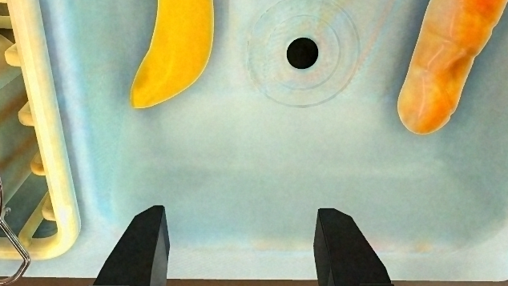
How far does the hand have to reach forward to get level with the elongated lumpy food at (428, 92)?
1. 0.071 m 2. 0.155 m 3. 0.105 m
1
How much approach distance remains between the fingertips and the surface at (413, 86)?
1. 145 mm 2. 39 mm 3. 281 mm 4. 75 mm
4
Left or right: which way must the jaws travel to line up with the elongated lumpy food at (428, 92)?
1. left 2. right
2
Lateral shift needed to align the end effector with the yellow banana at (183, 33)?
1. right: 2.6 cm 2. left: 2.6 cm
2
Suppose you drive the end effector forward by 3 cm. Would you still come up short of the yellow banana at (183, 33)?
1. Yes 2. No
1
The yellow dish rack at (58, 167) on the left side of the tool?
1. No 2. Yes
2
